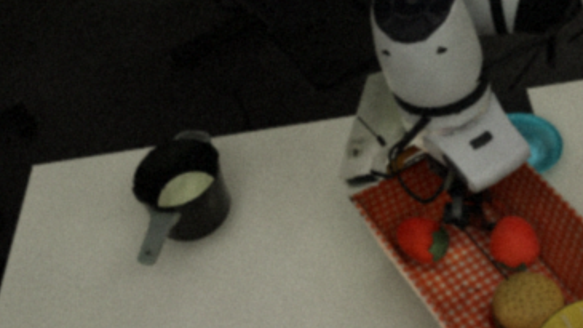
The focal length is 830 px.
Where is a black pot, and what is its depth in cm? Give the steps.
Pixel: (171, 162)
Opposite edges: (149, 152), (195, 241)
Span in the image = √((195 - 149)² + (241 - 152)²) = 100 px
Physical span ≈ 13.0 cm
Distance = focal length · physical span / span in the image = 830 · 13.0 / 100 = 107.9 cm
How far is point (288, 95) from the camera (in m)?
2.29
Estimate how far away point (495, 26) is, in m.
0.75
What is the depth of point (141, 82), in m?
2.51
